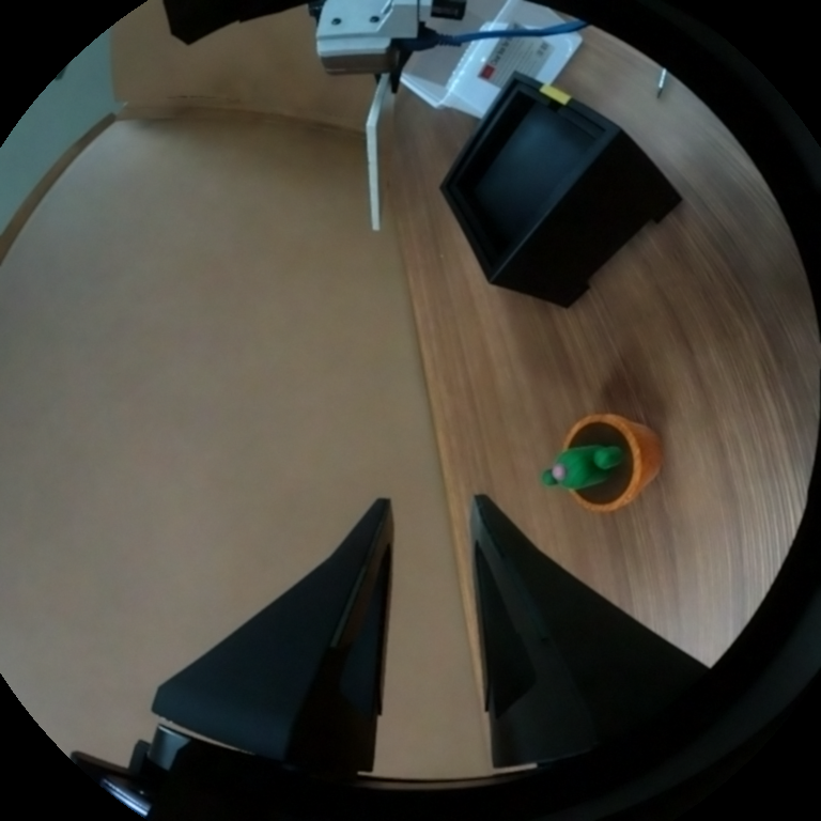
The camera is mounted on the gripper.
gripper approach distance the plinth near (536, 153): 7.5 inches
EE vertical move in image to aim at the plinth near (536, 153): Up
measured depth of the tile near (375, 136): 6.4 inches
fingertip-to-cactus near (603, 462) distance: 4.0 inches
pixel (190, 535) fingertip range: 12.4 inches
pre-approach fingertip alignment for the tile near (375, 136): Left 1.2 inches / up 5.9 inches
end effector proximity winner pixel (421, 394) vs pixel (561, 401): Pixel (561, 401)
sideways alignment to the plinth near (536, 153): Right 3.4 inches
